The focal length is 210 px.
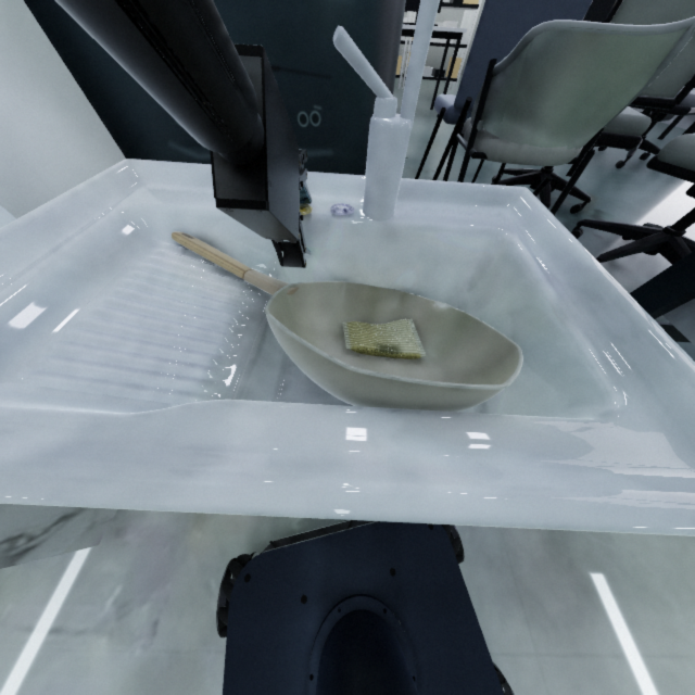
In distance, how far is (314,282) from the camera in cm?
35.3

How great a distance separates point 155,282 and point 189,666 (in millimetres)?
944

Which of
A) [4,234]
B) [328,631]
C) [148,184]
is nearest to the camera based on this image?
[4,234]

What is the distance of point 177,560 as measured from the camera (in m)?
0.64

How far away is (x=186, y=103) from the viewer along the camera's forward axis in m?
0.10

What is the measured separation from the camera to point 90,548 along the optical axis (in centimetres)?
64.4

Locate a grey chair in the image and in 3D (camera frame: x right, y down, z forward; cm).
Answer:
[533,97], at (62.5, -84.0, 70.1)

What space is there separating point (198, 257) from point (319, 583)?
2.195 feet

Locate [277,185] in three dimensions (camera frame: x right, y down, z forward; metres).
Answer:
(-0.056, -0.131, 0.168)

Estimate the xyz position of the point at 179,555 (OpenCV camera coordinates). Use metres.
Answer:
(-0.517, 0.641, 0.643)

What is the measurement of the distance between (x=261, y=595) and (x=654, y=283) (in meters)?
1.05

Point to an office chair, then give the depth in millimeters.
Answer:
(645,242), 971 millimeters

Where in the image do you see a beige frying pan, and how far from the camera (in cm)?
(487, 356), 27.9 cm

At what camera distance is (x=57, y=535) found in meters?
0.55

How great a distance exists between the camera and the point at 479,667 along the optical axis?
1.249 feet

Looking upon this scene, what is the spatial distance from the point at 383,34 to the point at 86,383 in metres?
0.72

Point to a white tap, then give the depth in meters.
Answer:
(393,130), 0.247 meters

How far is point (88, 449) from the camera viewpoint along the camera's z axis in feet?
0.44

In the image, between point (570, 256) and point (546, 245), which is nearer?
point (570, 256)

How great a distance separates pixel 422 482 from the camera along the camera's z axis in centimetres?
12.4

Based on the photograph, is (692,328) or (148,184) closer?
(148,184)

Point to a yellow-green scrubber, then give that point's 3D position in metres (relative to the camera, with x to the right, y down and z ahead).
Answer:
(369, 341), at (0.036, -0.010, 0.342)
